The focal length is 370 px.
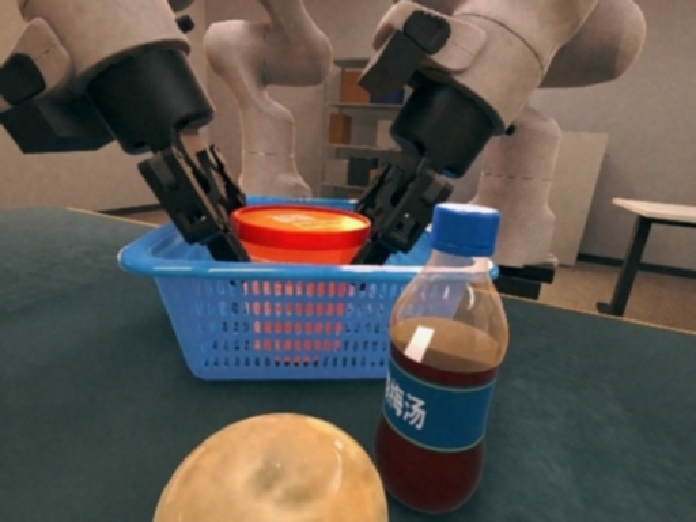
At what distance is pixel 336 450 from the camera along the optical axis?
0.115 meters

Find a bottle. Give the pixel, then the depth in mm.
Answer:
[442, 352], 165 mm

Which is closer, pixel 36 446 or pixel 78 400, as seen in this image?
pixel 36 446

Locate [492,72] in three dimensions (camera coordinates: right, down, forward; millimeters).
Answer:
(102, -133, 263)

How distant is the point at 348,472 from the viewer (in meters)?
0.108

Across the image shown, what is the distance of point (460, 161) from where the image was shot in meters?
0.289

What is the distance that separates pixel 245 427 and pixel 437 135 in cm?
23.8

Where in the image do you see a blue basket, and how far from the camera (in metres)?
(205, 297), 0.251 metres

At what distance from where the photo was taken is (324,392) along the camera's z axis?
0.290 metres

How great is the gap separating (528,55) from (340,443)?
0.281m

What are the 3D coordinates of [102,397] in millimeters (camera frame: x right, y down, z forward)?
(-174, 97, 265)

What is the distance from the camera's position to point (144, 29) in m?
0.236

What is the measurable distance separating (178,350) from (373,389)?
17.5 centimetres

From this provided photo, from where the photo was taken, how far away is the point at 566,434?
265mm

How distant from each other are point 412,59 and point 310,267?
0.514ft

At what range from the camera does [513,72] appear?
26.5 cm

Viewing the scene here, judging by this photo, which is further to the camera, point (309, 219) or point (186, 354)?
point (309, 219)

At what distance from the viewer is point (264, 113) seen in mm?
741

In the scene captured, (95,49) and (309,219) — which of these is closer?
(95,49)
